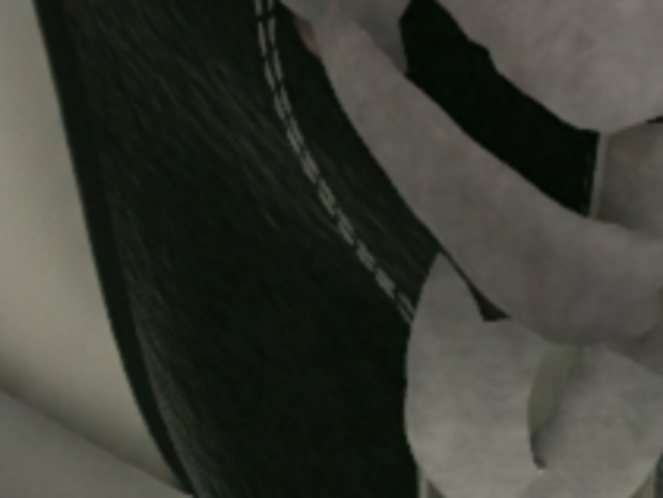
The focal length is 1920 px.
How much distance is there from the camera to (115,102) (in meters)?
0.175

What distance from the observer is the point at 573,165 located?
114 millimetres

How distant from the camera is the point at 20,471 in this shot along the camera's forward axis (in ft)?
0.773

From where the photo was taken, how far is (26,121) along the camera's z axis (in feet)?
0.714

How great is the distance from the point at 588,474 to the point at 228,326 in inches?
1.46

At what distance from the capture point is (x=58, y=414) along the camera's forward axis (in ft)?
0.813

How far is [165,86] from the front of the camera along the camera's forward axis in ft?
0.533

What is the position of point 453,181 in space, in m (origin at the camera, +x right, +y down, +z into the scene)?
(0.007, -0.004, 0.118)

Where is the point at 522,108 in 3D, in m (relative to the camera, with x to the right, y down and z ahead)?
(0.012, -0.008, 0.116)

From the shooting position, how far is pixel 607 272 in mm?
113

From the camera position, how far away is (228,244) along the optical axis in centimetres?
17.0

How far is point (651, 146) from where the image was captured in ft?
0.365

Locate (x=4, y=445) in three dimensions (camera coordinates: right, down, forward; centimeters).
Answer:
(-3.9, 2.3, 23.6)
